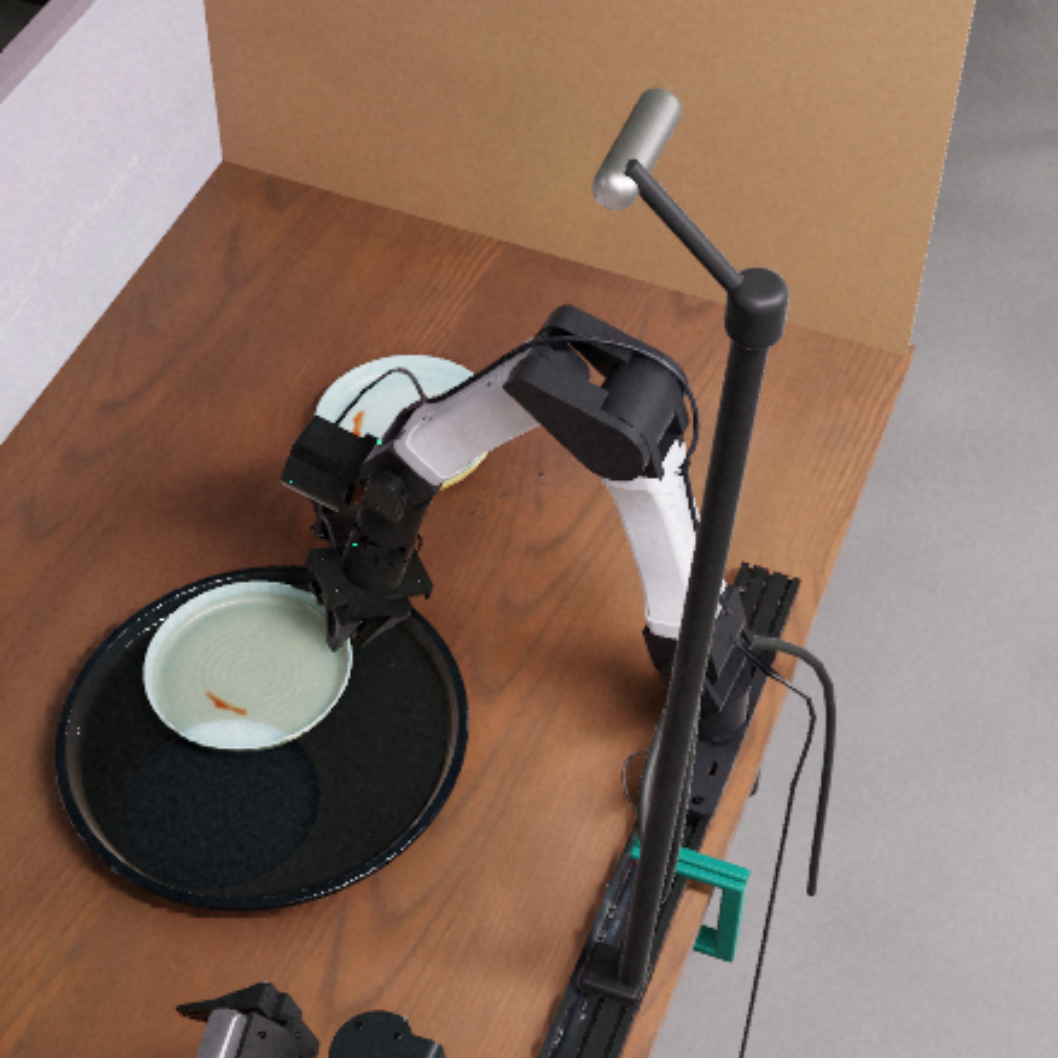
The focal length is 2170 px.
The estimated depth of the light blue plate located at [228, 733] from the camera is 1.93m.
For the round black tray located at [254, 817], the width is 0.36m.
The distance between the camera and the round black tray located at [254, 817] comes out to 1.88m.
